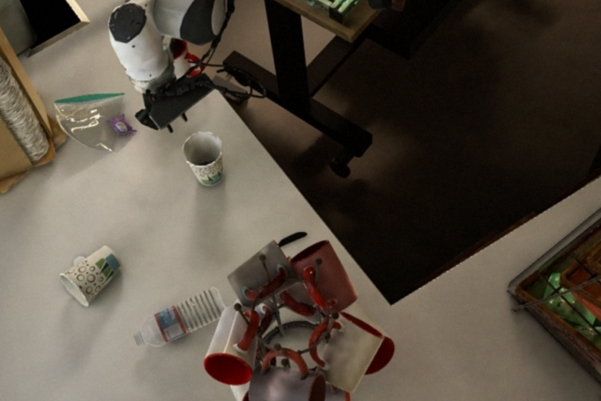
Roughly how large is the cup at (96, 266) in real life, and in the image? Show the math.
Physical span ~ 13.2 cm
Edge pixels: (70, 293), (112, 251)
Span in the image = sqrt((112 - 70)**2 + (293 - 251)**2) = 59 px
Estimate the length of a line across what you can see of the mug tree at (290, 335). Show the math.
Physical span ~ 28.2 cm
Edge pixels: (218, 381), (357, 293)
Span in the image = sqrt((357 - 218)**2 + (381 - 293)**2) = 165 px
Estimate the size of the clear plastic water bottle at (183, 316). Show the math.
Physical span ~ 19.3 cm
Edge pixels: (135, 340), (222, 299)
Span in the image = sqrt((222 - 135)**2 + (340 - 299)**2) = 96 px
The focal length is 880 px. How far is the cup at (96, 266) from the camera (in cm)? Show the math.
Distance from the camera = focal length * physical span / span in the image = 880 * 13.2 / 59 = 196.9 cm
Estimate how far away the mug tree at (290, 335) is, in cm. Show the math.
Distance from the camera = focal length * physical span / span in the image = 880 * 28.2 / 165 = 150.4 cm
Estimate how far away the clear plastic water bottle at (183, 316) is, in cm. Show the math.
Distance from the camera = focal length * physical span / span in the image = 880 * 19.3 / 96 = 176.9 cm
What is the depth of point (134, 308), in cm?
183.8
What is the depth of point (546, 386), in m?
1.635
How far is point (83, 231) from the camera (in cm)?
195.1
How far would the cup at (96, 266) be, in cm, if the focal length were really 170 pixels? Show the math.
Distance from the camera = focal length * physical span / span in the image = 170 * 13.2 / 59 = 38.0 cm
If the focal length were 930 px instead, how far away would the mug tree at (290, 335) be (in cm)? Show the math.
Distance from the camera = focal length * physical span / span in the image = 930 * 28.2 / 165 = 158.9 cm
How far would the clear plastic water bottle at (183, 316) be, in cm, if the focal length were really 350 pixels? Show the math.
Distance from the camera = focal length * physical span / span in the image = 350 * 19.3 / 96 = 70.4 cm
